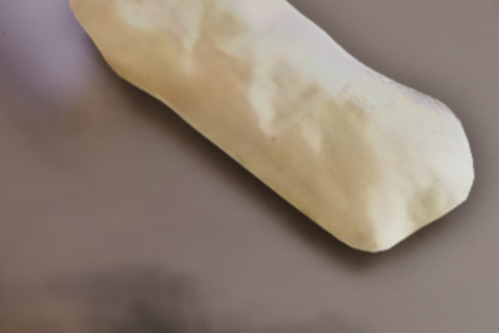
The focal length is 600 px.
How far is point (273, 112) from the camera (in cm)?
16.1
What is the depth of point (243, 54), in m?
0.17
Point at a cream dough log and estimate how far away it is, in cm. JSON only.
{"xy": [257, 95], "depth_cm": 16.3}
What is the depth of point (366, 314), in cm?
16.5
